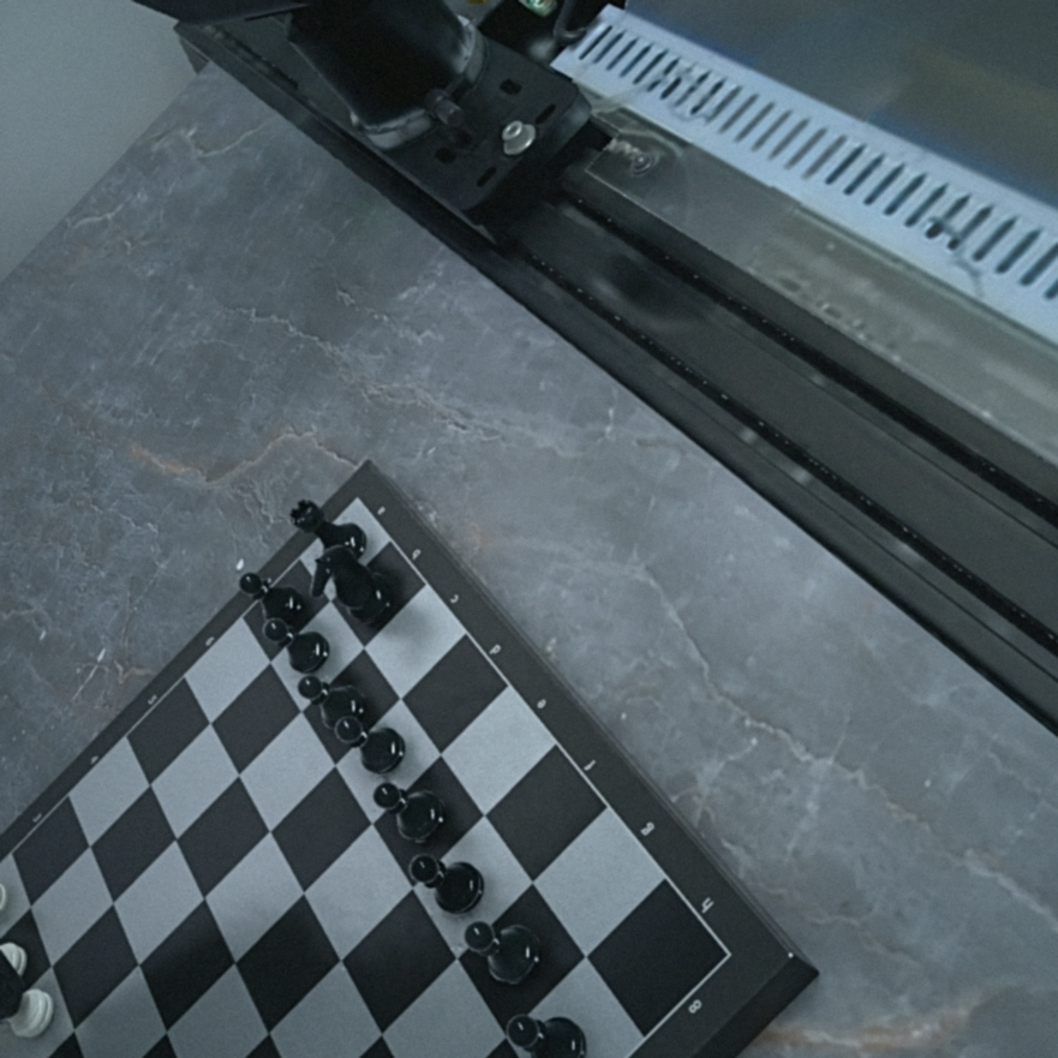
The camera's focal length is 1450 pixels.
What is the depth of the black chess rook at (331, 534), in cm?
53.5
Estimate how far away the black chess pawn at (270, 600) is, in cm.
52.9
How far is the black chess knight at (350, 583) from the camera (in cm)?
52.9
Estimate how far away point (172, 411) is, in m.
0.687
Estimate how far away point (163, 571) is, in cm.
62.9
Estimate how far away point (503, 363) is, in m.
0.576
